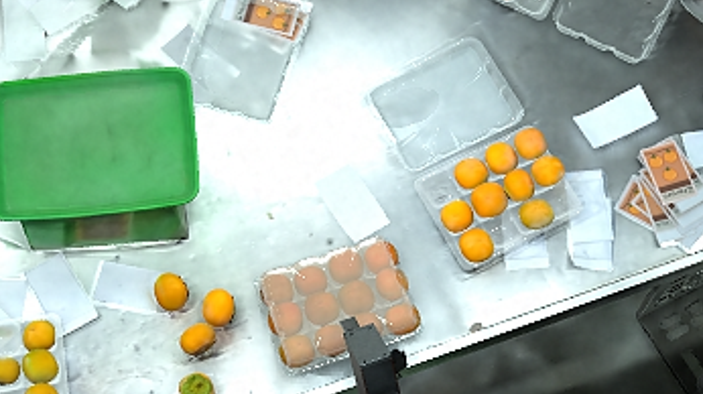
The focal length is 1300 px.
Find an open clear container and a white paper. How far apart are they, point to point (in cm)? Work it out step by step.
Open clear container: at (470, 112), depth ≈ 202.9 cm
White paper: at (352, 198), depth ≈ 197.7 cm
Difference across the image ≈ 22.8 cm
Depth difference = 202.9 - 197.7 = 5.2 cm
Distance = sqrt(difference across the image^2 + depth difference^2) = sqrt(22.8^2 + 5.2^2) = 23.4 cm
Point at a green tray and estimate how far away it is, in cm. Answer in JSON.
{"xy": [27, 143], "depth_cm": 185.9}
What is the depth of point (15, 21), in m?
2.027
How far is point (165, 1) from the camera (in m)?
2.062
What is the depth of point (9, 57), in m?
2.006
